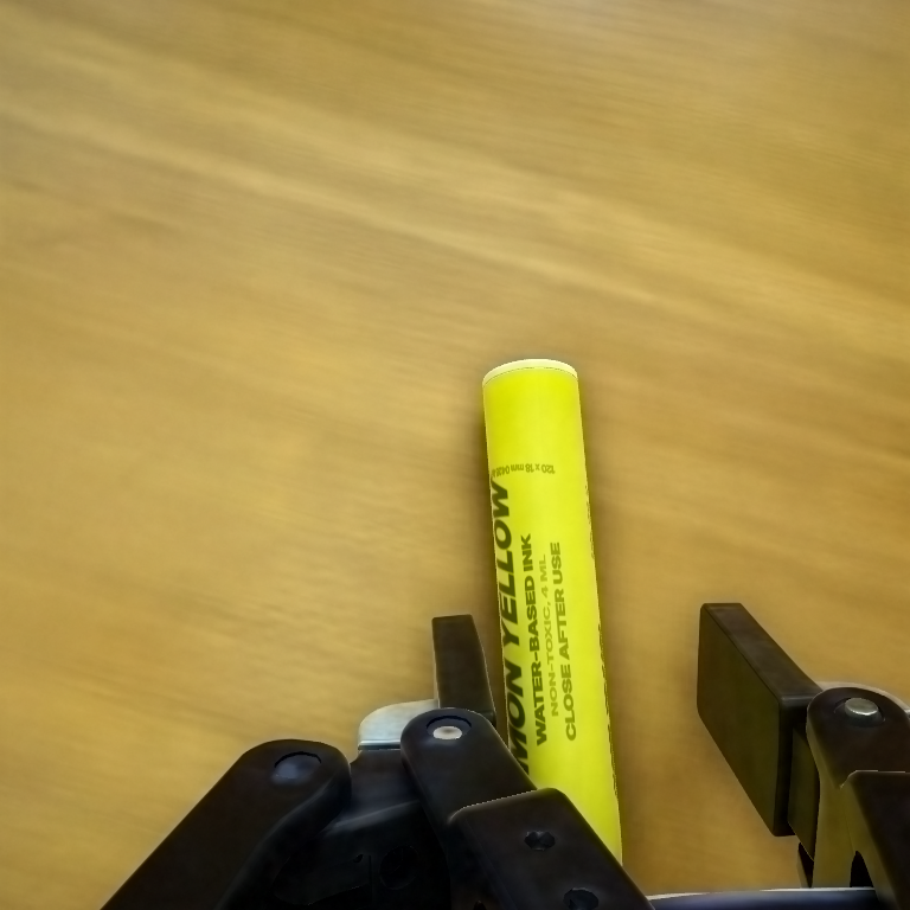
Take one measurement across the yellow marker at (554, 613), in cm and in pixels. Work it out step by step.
Real size ≈ 1.7 cm
Endpoints: (500, 619), (598, 609)
Size in the image = sqrt((598 - 500)^2 + (619 - 609)^2) = 99 px
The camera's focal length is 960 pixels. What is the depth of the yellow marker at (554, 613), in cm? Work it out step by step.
Depth = focal length * real size / size in the image = 960 * 1.7 / 99 = 16.5 cm
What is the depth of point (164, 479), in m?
0.184
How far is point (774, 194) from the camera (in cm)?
21.5
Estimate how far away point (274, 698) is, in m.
0.172
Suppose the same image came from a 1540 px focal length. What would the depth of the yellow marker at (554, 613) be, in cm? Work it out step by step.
Depth = focal length * real size / size in the image = 1540 * 1.7 / 99 = 26.4 cm
